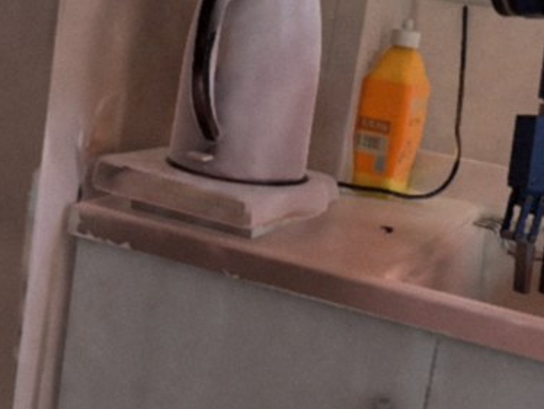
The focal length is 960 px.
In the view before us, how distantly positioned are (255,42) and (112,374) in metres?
0.40

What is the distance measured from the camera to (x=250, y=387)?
1024 millimetres

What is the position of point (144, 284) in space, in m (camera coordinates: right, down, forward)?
(-0.138, 0.087, 1.057)

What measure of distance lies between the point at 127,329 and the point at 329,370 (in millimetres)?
237

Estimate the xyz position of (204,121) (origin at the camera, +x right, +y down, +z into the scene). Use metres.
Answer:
(-0.072, -0.088, 1.026)

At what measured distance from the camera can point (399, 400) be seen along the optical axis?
0.96m

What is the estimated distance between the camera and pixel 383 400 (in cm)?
95.9

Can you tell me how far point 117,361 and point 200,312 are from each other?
12.4 centimetres

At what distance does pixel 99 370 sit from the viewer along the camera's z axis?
109.7 centimetres

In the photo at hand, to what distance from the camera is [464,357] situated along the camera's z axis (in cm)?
92.7

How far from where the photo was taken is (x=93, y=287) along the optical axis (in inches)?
42.67

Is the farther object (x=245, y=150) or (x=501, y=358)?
(x=245, y=150)

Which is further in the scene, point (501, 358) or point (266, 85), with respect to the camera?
point (266, 85)

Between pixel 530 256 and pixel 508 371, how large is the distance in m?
0.18

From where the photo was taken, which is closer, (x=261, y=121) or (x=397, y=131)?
(x=261, y=121)

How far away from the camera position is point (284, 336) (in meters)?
1.00

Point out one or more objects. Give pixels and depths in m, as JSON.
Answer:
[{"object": "orange bottle", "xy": [377, 118], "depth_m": 1.348}, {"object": "white electric kettle", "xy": [240, 50], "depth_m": 1.032}, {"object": "pale flat slab", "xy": [169, 200], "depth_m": 1.038}]

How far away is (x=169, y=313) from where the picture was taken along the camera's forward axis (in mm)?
1050
